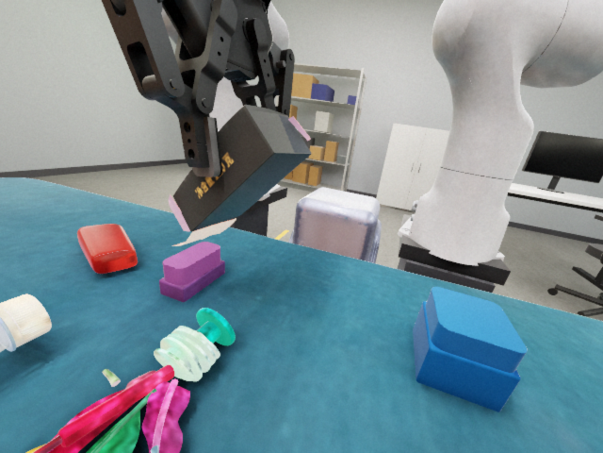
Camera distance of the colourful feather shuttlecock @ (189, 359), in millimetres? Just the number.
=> 172
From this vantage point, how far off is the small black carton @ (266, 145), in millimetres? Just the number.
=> 149
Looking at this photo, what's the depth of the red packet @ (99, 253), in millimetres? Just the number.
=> 286
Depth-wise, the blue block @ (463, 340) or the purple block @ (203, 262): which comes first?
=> blue block
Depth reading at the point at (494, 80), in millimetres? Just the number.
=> 286
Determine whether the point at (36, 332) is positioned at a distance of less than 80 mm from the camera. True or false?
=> False
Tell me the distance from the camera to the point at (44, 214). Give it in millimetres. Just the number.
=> 426
